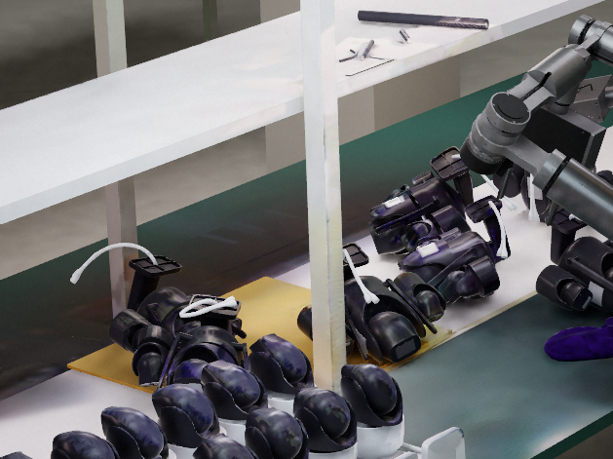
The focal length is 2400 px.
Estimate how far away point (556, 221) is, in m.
4.045
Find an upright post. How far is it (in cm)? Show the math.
Location: (325, 181)
Edge pixels: (308, 198), (341, 197)
Span in the image = √((341 − 308)² + (198 − 197)²) = 33 px
True span ≈ 5.0 cm
Distance = focal length × true span / span in the image = 2400 × 5.0 / 33 = 363.6 cm
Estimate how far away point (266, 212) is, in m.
4.567
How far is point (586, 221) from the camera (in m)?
3.413
